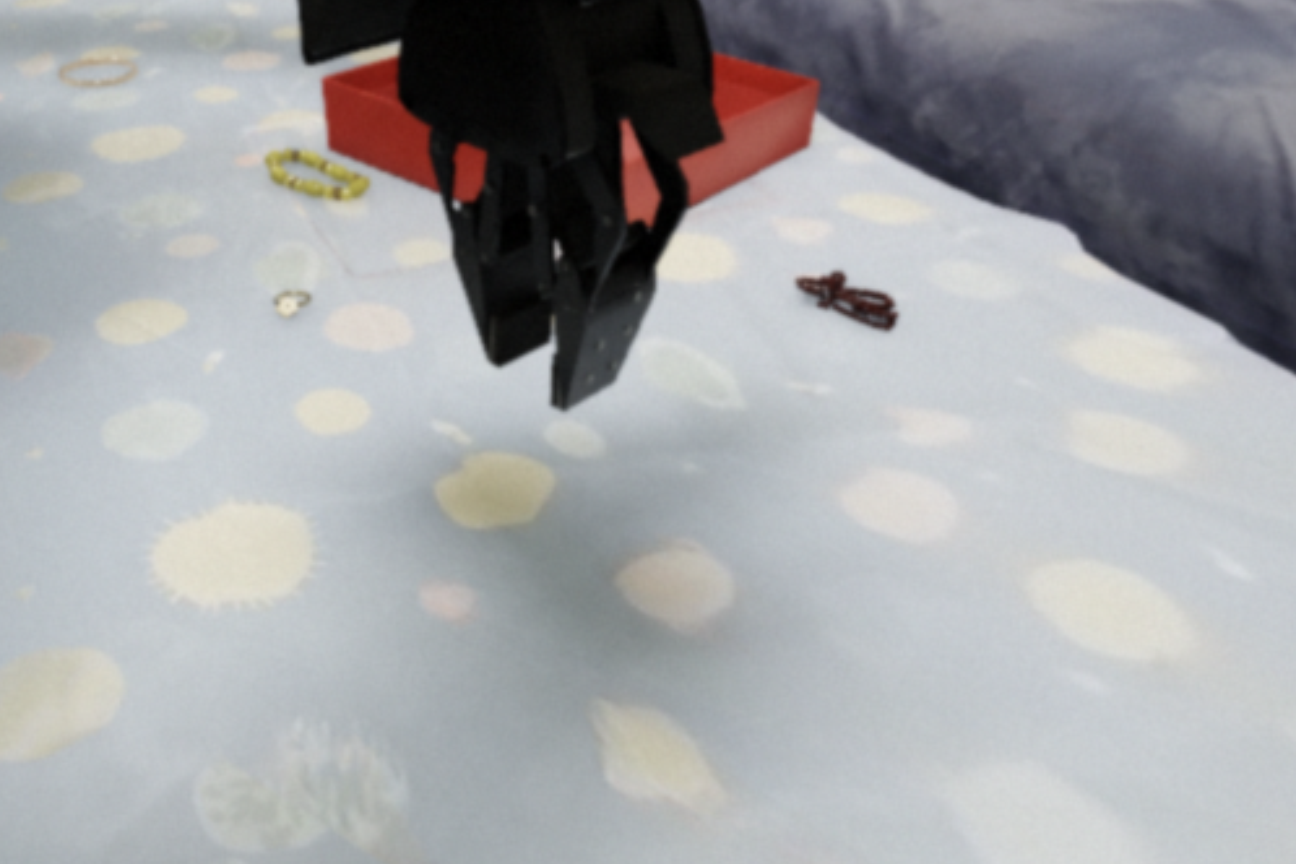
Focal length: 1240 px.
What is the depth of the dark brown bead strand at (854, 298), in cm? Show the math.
Real span ≈ 5.7 cm
Endpoints: (799, 278), (897, 314)
Span in the image = √((897 - 799)² + (314 - 278)²) = 104 px
Depth = focal length · real span / span in the image = 1240 · 5.7 / 104 = 68.0 cm
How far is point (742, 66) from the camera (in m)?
0.886
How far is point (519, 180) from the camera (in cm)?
39.9
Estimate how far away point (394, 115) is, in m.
0.789
